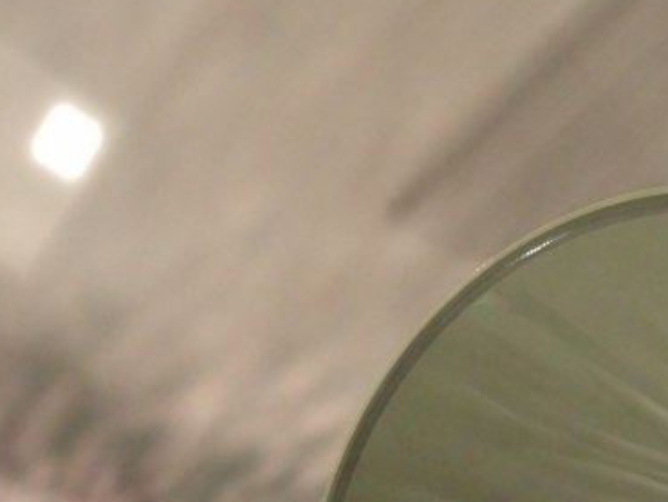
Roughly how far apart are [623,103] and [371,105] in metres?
0.136

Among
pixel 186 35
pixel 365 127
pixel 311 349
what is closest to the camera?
pixel 186 35

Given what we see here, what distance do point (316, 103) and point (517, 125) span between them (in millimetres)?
102

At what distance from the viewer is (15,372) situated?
38.9cm

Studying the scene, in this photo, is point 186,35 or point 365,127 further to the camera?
point 365,127

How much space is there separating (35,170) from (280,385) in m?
0.201

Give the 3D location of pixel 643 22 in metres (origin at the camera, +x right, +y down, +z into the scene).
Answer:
(0.152, -0.114, 0.307)

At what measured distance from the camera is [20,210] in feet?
1.058

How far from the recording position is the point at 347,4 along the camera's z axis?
285 mm

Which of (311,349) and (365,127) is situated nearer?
(365,127)

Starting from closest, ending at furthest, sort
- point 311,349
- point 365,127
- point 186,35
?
point 186,35
point 365,127
point 311,349

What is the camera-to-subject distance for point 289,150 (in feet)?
1.071

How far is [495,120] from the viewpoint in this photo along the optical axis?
13.06 inches

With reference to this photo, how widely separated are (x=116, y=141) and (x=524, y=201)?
8.42 inches

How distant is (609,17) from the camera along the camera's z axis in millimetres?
303

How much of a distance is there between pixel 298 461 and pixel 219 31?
1.033ft

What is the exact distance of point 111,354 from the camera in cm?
39.1

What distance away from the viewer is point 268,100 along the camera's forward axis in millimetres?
308

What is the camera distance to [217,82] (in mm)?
299

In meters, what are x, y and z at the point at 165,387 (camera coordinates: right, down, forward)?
(-0.105, 0.083, 0.414)

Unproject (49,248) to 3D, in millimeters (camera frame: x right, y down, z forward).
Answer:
(-147, -1, 339)

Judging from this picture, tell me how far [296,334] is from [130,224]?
120mm
